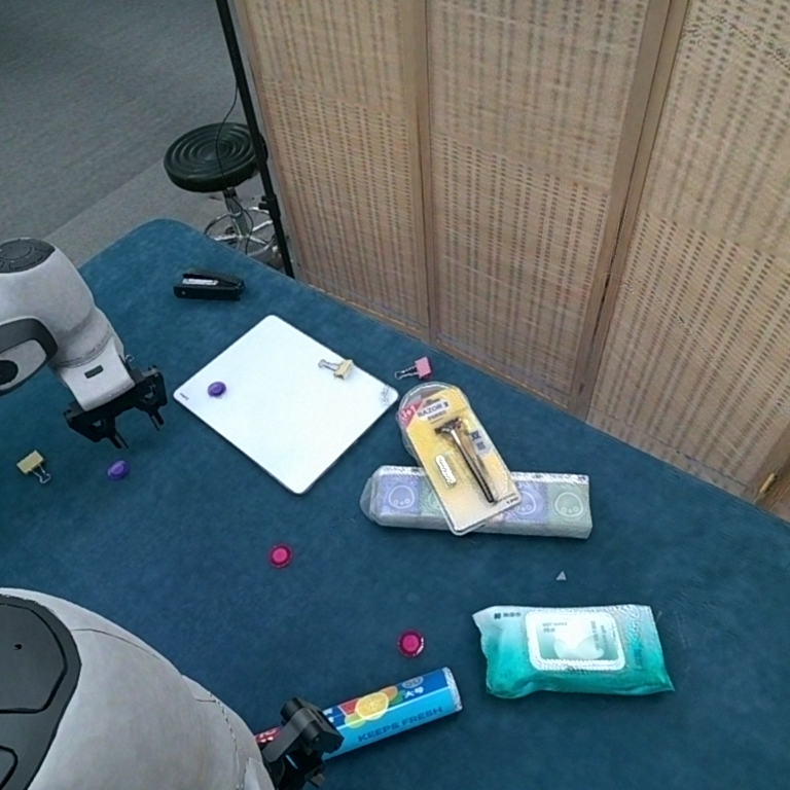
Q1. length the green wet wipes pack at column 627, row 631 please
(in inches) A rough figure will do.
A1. It's 8in long.

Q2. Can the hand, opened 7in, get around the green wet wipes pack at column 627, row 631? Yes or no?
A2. yes

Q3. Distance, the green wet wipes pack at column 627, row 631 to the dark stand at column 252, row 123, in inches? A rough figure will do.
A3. It comes to 57in.

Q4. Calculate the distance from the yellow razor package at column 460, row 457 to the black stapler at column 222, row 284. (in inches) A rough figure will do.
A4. That's roughly 23in.

